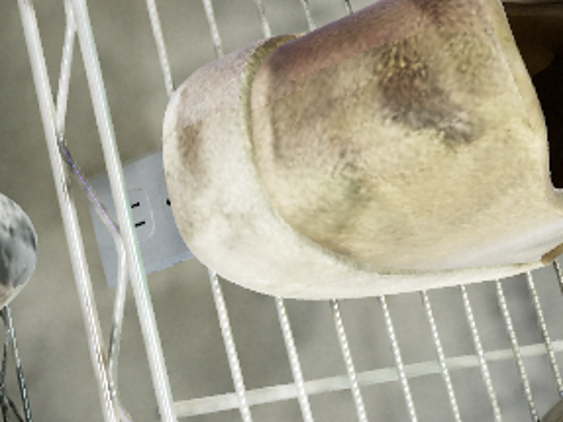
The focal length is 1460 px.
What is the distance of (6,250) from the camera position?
88.7 centimetres

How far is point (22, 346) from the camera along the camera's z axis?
1.02m

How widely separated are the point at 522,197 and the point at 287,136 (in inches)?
2.68

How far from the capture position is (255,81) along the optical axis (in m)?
0.41

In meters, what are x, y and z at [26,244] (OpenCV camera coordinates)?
(-0.160, 0.021, 0.912)

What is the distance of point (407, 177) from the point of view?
1.274ft

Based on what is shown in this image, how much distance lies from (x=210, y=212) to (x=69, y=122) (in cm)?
60.8

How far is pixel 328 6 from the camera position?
0.88m

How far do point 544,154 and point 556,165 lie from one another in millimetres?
190

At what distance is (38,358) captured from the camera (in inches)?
39.87

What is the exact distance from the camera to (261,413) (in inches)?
35.77

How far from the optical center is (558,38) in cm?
60.9

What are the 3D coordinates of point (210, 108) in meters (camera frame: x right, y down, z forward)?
(-0.020, -0.029, 0.408)
